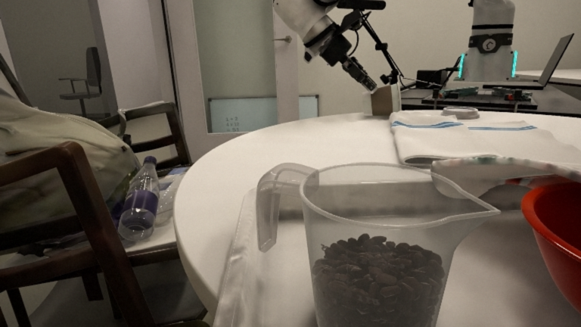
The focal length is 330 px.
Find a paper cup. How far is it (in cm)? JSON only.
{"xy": [389, 102], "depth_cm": 81.6}
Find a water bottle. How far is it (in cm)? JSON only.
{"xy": [135, 210], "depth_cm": 61.9}
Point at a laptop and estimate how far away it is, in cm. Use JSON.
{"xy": [554, 62], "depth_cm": 149.4}
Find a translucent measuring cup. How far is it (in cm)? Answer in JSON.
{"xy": [360, 270], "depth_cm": 14.5}
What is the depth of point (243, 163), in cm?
51.7
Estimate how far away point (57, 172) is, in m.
0.61
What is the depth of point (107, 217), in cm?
49.4
